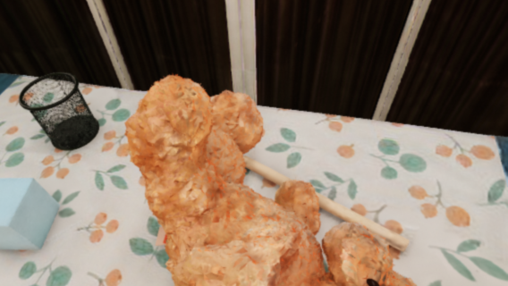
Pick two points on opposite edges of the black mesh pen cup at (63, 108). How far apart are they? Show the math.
Real size ~ 8.2 cm
Edges: (41, 127), (81, 94)
Apparent size = sqrt((81 - 41)**2 + (127 - 94)**2) = 52 px
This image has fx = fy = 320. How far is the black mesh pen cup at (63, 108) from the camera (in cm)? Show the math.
Depth = focal length * real size / apparent size = 320 * 8.2 / 52 = 50.5 cm
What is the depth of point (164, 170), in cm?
29.8
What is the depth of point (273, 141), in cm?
50.8
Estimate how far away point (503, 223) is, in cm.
38.6
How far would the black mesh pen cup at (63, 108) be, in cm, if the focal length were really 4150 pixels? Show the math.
Depth = focal length * real size / apparent size = 4150 * 8.2 / 52 = 654.4 cm
